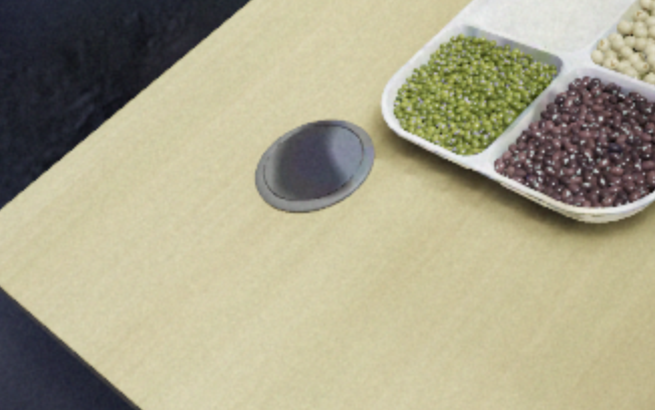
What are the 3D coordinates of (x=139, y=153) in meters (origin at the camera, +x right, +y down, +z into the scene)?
(-0.105, -0.029, 0.508)

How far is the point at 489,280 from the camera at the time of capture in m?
0.380

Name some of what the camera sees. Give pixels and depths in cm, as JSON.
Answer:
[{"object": "white divided tray", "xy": [561, 65], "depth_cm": 43.1}]

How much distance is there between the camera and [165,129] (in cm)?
51.5

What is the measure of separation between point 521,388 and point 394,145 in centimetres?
15.7

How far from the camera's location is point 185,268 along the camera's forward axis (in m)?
0.439

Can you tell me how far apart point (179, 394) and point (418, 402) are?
0.108 metres

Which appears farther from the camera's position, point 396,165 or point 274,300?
point 396,165

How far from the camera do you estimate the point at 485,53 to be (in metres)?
0.455

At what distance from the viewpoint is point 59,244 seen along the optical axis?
47.8 cm

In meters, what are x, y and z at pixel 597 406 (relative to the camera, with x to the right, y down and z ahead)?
(0.103, 0.078, 0.326)

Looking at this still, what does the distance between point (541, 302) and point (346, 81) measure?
7.49 inches

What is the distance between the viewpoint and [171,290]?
0.432 meters

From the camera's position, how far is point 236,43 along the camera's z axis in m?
0.551

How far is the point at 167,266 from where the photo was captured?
0.444 metres

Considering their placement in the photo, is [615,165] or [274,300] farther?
[274,300]

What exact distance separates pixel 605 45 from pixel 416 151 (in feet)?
0.356
